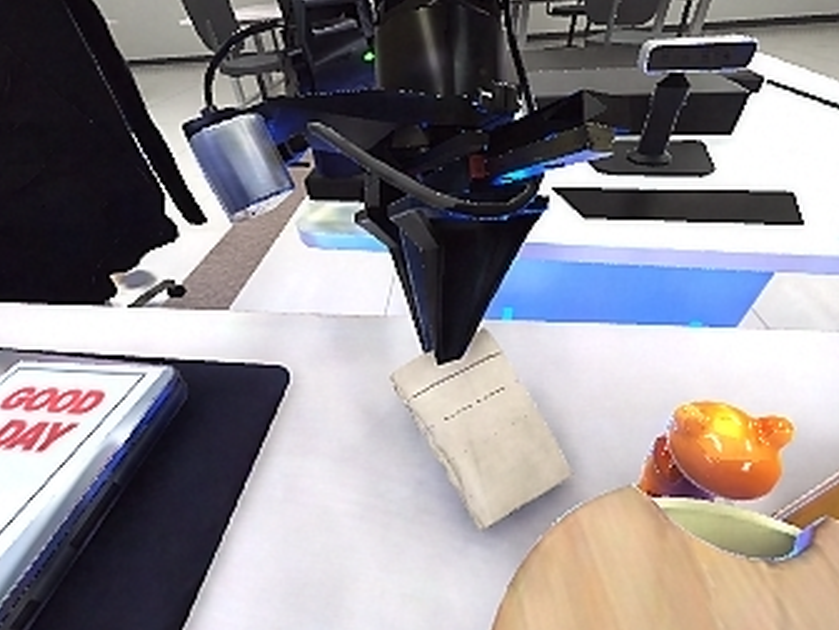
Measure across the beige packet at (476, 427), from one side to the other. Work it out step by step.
Real size ≈ 5.0 cm
Opposite edges: (434, 452), (529, 396)
Size in pixels = √((529 - 434)² + (452 - 396)²) = 110 px
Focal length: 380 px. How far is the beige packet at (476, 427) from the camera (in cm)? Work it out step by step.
Depth = focal length · real size / size in pixels = 380 · 5.0 / 110 = 17.3 cm
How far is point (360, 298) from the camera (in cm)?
140.7
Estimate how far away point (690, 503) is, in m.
0.09
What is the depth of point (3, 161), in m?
0.66
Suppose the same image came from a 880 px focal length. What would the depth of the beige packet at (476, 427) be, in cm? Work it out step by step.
Depth = focal length · real size / size in pixels = 880 · 5.0 / 110 = 40.0 cm
